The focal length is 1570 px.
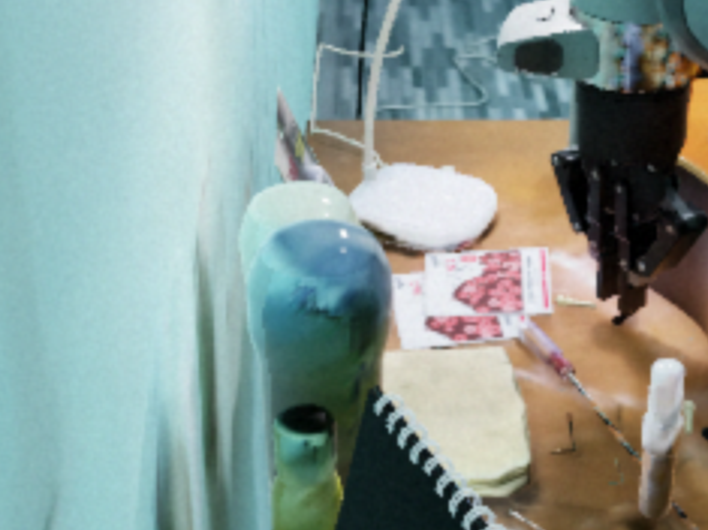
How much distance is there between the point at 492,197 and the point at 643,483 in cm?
36.3

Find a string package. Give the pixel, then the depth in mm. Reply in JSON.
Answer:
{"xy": [459, 284], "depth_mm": 1138}

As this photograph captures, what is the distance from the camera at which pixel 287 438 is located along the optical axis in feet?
2.620

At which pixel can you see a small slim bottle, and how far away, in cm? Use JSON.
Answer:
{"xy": [661, 456], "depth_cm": 88.9}

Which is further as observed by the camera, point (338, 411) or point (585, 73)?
point (585, 73)

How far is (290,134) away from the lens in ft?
3.467

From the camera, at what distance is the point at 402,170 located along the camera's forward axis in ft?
4.093

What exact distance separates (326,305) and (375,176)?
17.20 inches

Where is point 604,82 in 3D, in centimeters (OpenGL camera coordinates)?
(15.4, 11.2, -95.5)

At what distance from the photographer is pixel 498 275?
1.148 m

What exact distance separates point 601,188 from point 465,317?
0.142 meters

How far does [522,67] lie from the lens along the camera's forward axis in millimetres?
972

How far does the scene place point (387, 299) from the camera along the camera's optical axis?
0.826m

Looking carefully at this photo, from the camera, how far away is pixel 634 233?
3.370 ft

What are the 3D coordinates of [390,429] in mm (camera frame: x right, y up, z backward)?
(16, -73, -705)

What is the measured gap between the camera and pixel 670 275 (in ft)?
3.638

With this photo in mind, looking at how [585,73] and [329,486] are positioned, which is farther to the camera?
[585,73]

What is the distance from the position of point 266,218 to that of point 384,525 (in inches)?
9.13
